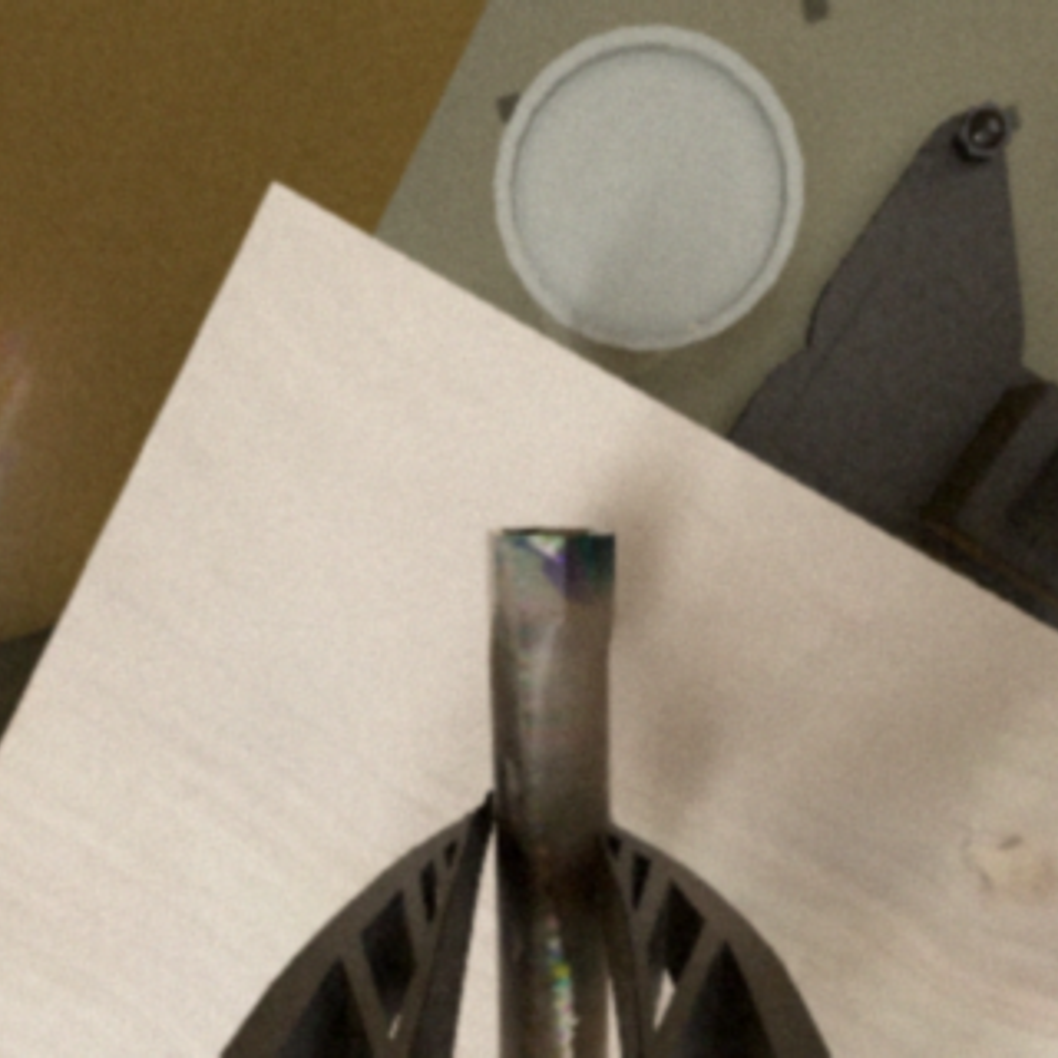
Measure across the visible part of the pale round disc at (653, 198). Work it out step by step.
Real span ≈ 23.3 cm
Opposite edges: (571, 49), (724, 327)
Apparent span = √((724 - 571)² + (327 - 49)²) = 317 px
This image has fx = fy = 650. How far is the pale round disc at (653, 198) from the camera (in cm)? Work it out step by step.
Depth = focal length × real span / apparent span = 650 × 23.3 / 317 = 47.8 cm
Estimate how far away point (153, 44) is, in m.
0.429
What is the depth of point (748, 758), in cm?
18.6
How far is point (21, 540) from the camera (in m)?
0.547
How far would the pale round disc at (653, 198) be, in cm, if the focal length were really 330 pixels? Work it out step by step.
Depth = focal length × real span / apparent span = 330 × 23.3 / 317 = 24.3 cm
